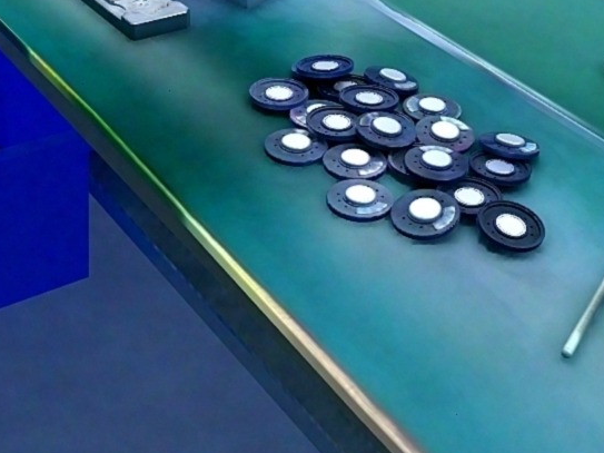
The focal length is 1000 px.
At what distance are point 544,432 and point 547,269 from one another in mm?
115

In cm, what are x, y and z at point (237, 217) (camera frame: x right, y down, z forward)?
(-3.4, -0.5, 53.6)

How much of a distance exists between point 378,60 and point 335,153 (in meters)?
0.13

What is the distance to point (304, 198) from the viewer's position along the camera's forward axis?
55.3 cm

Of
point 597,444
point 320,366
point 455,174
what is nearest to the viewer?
point 597,444

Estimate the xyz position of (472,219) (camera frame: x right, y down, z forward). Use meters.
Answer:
(0.093, -0.004, 0.543)

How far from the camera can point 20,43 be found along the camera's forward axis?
2.257 feet

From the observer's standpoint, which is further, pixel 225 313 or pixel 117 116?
pixel 225 313

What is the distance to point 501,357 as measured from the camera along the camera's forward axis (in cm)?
45.6

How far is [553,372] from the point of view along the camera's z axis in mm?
449

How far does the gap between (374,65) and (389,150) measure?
0.405 feet

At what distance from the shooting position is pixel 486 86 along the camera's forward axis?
0.67m

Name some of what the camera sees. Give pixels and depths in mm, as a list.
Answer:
- empty tray (148,10): 712 mm

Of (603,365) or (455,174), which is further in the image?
(455,174)

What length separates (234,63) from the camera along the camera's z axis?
0.68 m

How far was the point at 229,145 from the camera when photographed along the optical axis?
594 mm

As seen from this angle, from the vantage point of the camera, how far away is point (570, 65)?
0.70 metres

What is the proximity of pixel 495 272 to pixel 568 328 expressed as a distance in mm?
51
